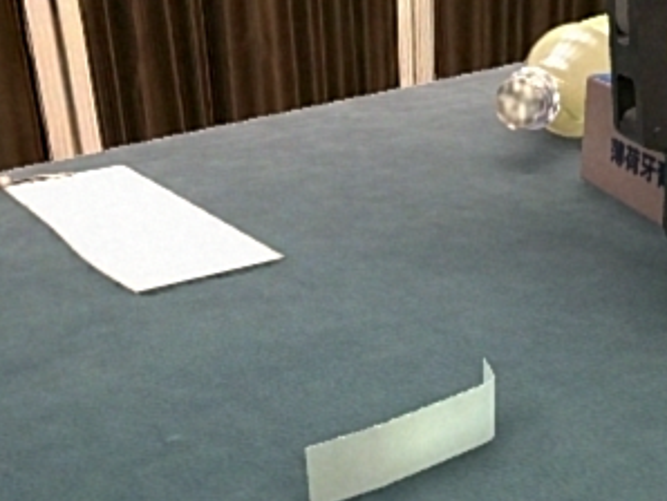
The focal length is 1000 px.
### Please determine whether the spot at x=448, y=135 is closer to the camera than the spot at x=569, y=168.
no

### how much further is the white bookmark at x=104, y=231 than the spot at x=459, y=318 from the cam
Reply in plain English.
The white bookmark at x=104, y=231 sits deeper in the scene than the spot at x=459, y=318, by 121 mm.

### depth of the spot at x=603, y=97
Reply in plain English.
From the lens, the spot at x=603, y=97 is about 466 mm away.

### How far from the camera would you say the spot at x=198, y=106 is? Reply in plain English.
The depth of the spot at x=198, y=106 is 1169 mm.

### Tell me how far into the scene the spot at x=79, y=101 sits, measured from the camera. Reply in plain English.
Judging by eye, the spot at x=79, y=101 is 1037 mm from the camera.

